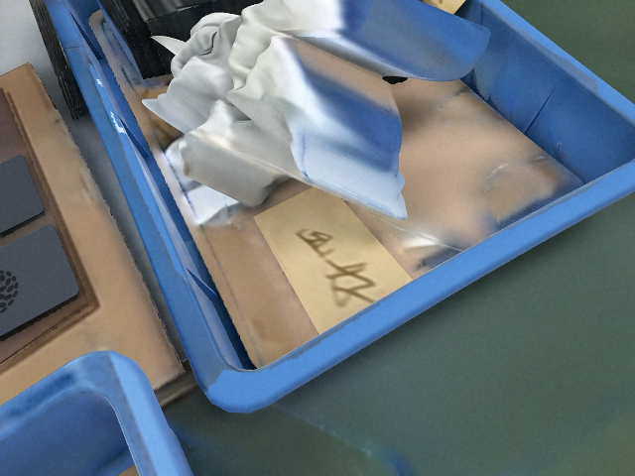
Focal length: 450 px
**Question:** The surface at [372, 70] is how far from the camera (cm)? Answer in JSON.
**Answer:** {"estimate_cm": 23.5}

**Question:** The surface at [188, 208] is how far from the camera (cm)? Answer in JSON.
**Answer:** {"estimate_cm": 27.4}

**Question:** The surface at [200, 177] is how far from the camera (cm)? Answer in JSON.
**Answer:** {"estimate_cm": 25.2}

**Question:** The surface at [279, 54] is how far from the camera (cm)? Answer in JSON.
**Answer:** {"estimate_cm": 21.0}

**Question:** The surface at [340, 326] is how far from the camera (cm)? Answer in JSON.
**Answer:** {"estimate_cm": 18.2}

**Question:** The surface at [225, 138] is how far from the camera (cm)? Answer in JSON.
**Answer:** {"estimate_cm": 22.1}

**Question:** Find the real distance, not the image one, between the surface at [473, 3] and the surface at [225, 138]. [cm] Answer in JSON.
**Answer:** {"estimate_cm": 18.3}

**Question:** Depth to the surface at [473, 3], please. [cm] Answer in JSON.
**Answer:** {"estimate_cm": 28.3}

